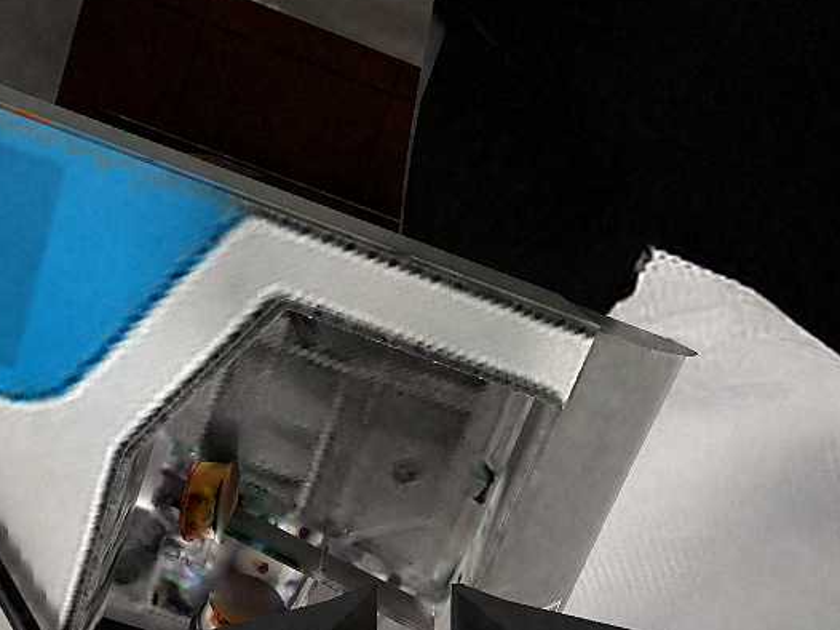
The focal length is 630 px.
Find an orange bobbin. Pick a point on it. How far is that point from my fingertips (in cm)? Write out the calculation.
Where the fingertips would meet: pixel (414, 612), depth ≈ 14.4 cm
Orange bobbin: pixel (210, 517), depth ≈ 15.4 cm
Ahead = object depth - fingertip depth = 15.4 - 14.4 = 1.0 cm
Right of the fingertips ≈ -5.0 cm
Down from the fingertips ≈ -1.9 cm
Straight-line distance = sqrt(ahead^2 + right^2 + down^2) = sqrt(1.0^2 + (-5.0)^2 + (-1.9)^2) = 5.4 cm
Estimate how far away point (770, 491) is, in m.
0.294
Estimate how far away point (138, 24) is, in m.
0.849
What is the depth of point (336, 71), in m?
0.860
